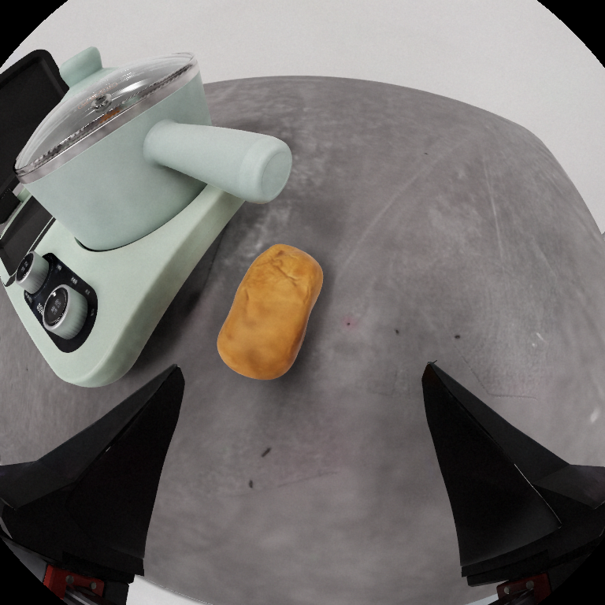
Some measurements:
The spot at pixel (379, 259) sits 21.2 cm from the camera.
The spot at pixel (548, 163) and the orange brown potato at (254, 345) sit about 62.2 cm from each other.
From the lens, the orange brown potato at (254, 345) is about 13.2 cm away.
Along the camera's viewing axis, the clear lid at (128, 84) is 8.7 cm out.
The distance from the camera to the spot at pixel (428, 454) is 14.9 cm.
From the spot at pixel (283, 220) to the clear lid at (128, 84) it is 17.1 cm.
